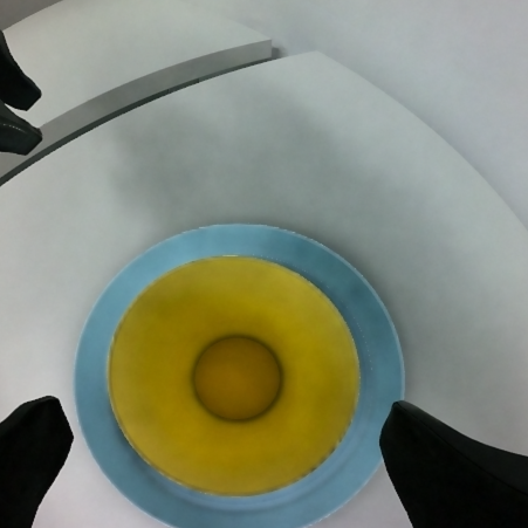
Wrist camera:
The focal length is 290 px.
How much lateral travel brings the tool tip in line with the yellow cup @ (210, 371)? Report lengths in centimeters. Left 1.1 cm.
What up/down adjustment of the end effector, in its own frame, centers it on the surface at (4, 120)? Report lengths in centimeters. Up 12.4 cm.
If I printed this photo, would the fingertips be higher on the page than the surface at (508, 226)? No.
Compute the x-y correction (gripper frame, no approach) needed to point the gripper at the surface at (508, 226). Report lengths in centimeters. Right 27.5 cm and up 5.6 cm.
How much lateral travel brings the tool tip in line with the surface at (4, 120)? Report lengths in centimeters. Left 13.6 cm.
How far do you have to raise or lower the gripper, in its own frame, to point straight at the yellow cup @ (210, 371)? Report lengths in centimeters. Down 2.4 cm.
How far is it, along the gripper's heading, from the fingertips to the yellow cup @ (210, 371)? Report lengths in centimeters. 7.4 cm.
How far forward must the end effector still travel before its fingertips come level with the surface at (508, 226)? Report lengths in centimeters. 13.0 cm.
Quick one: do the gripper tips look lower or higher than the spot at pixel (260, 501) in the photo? Higher.
